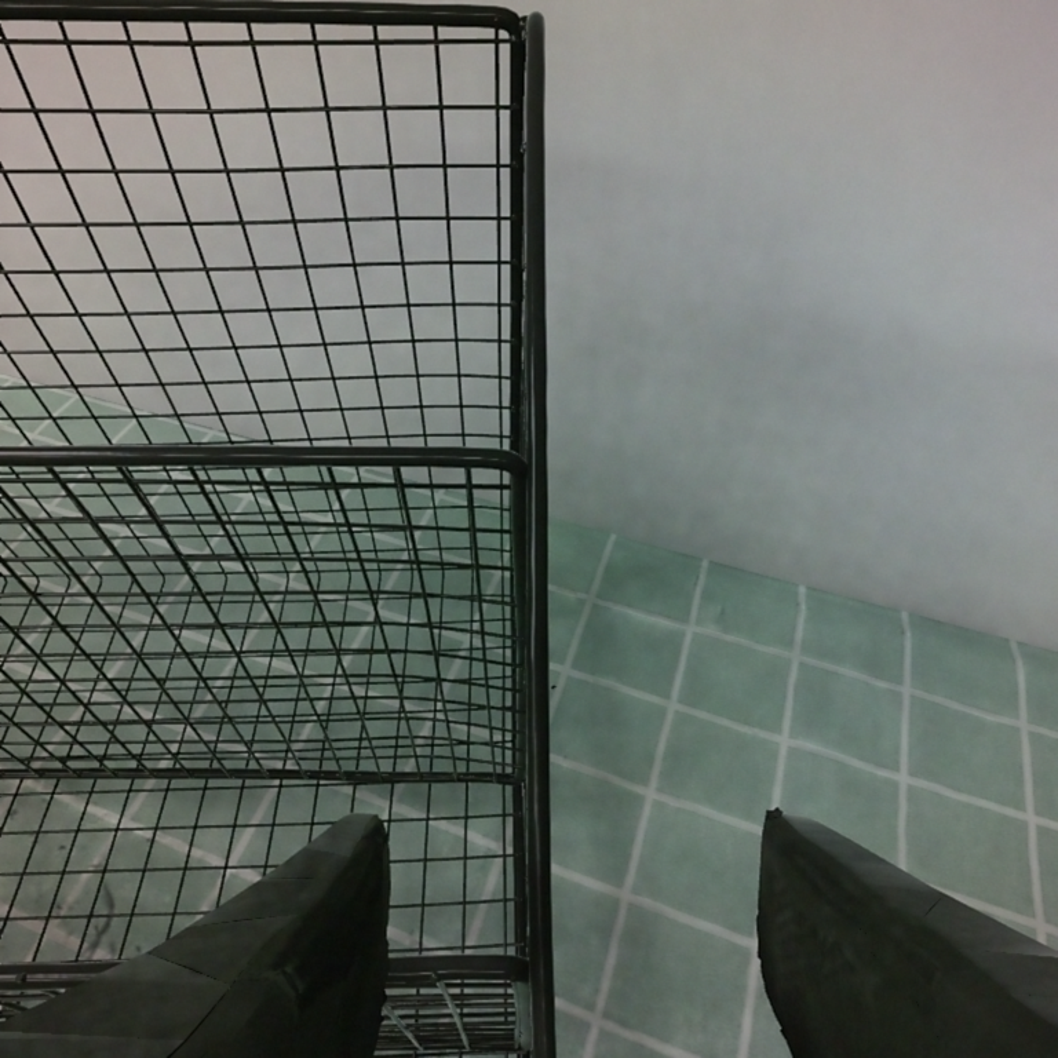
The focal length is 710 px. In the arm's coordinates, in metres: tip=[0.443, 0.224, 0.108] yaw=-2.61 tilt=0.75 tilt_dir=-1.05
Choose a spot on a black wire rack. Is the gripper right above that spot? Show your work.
Black wire rack: pixel (529, 402)
Spot straight below the gripper: (545, 1008)
Gap right in the image ~ -0.005 m
Gap up in the image ~ 0.076 m
Image right, in the arm's axes = (cos(yaw), sin(yaw)) = (cos(-2.61), sin(-2.61)) = (-0.862, -0.507)
Image up, in the arm's axes = (-sin(yaw), cos(yaw)) = (0.507, -0.862)
Move = gap right * image right + gap up * image up = -0.005 * (-0.862, -0.507) + 0.076 * (0.507, -0.862) = (0.043, -0.063) m
New position = tip + move = (0.443, 0.224) + (0.043, -0.063) = (0.486, 0.161) m
Length of the move = sqrt(0.043**2 + (-0.063)**2) = 0.076 m
Lined up (within 0.02 m)? 0.076 >= 0.02, so no
